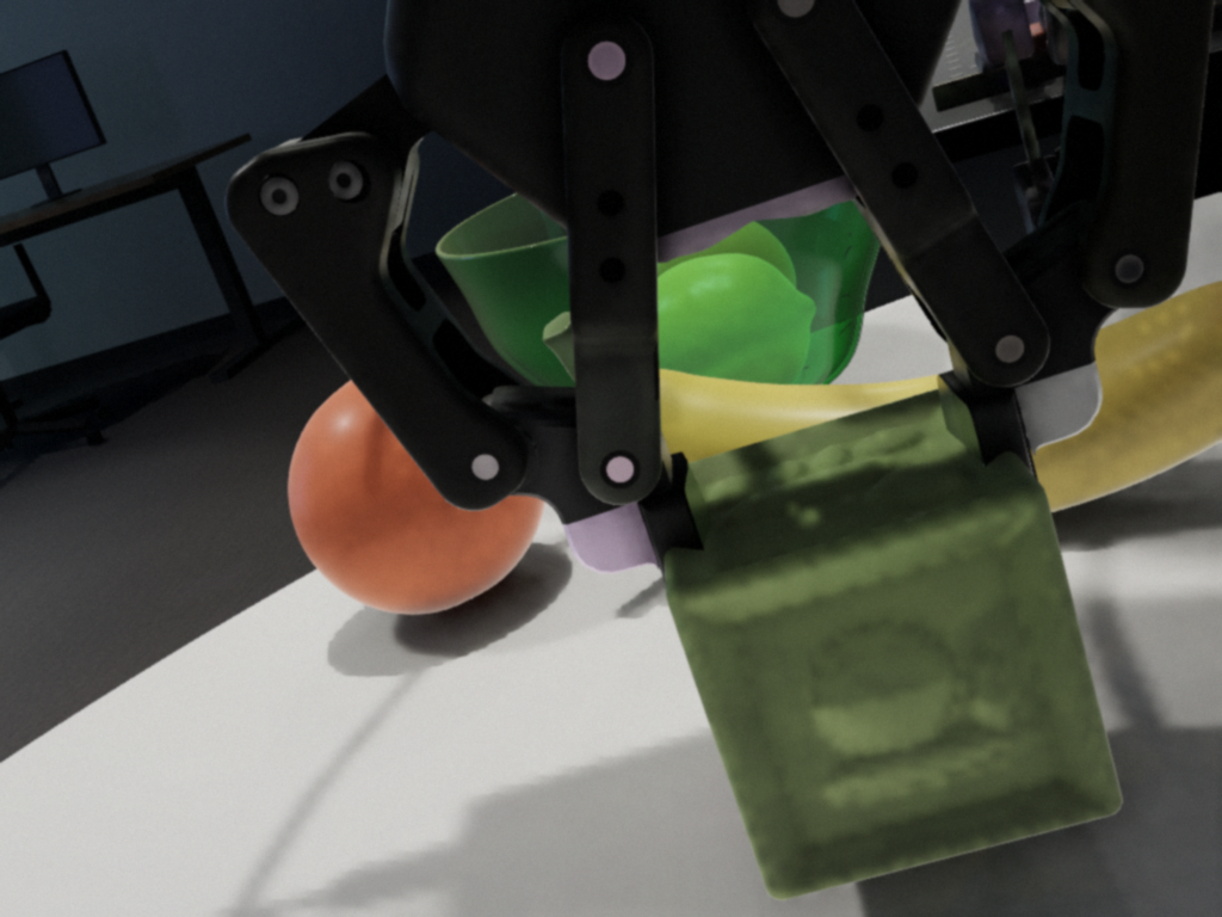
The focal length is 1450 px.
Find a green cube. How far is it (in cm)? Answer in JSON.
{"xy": [833, 732], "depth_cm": 21.0}
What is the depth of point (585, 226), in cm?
19.4
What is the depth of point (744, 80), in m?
0.195
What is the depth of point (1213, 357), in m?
0.301
